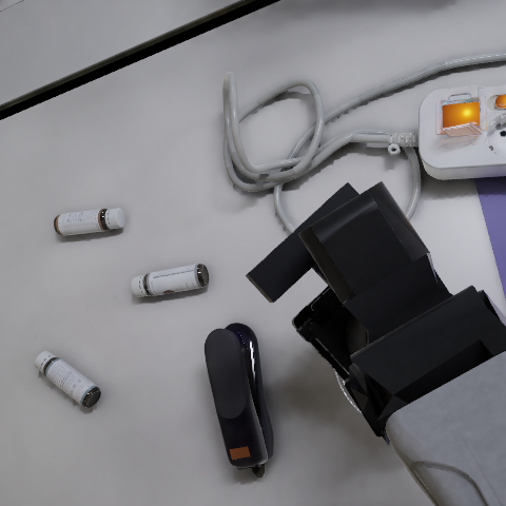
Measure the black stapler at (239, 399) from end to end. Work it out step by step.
True span ~ 12.8 cm
Endpoints: (227, 325), (252, 471)
Span in the image = sqrt((252 - 227)**2 + (471 - 325)**2) = 148 px
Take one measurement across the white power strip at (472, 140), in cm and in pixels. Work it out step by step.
True span ~ 8.1 cm
Endpoints: (469, 85), (475, 178)
Span in the image = sqrt((475 - 469)**2 + (178 - 85)**2) = 93 px
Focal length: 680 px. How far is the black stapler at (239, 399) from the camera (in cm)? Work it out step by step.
Distance = focal length * true span / span in the image = 680 * 12.8 / 148 = 58.8 cm
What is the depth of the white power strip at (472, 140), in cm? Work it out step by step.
Distance = focal length * true span / span in the image = 680 * 8.1 / 93 = 59.2 cm
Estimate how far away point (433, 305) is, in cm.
35.2
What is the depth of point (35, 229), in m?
0.78
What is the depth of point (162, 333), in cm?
69.4
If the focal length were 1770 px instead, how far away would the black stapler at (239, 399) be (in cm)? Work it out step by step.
Distance = focal length * true span / span in the image = 1770 * 12.8 / 148 = 153.1 cm
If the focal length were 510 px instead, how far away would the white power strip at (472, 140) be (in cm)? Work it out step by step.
Distance = focal length * true span / span in the image = 510 * 8.1 / 93 = 44.4 cm
